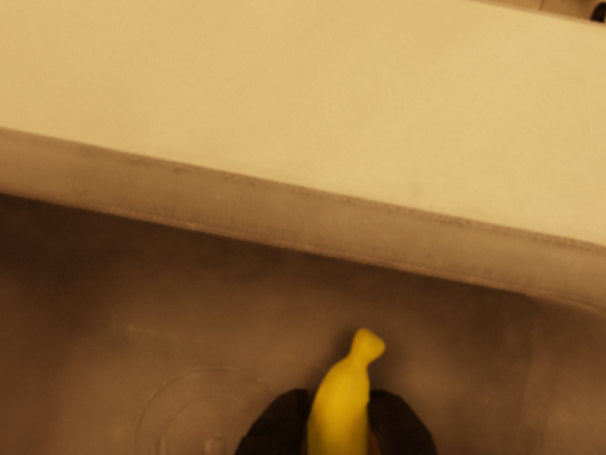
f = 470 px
The camera sees the surface at [35, 28] at a depth of 10.9cm.
Depth comparison of the surface at [242, 258] and the surface at [145, 18]: the farther is the surface at [242, 258].
The surface at [212, 392] lies at roughly 17.8cm from the camera.
Measured in 3D, the distance from the surface at [35, 28] to the surface at [218, 296] is 10.0cm.
Judging by eye, the surface at [218, 296] is 17.7cm from the camera.
From the lens, the surface at [438, 0] is about 10.2cm away.
The image puts the surface at [131, 157] at a depth of 10.4cm.
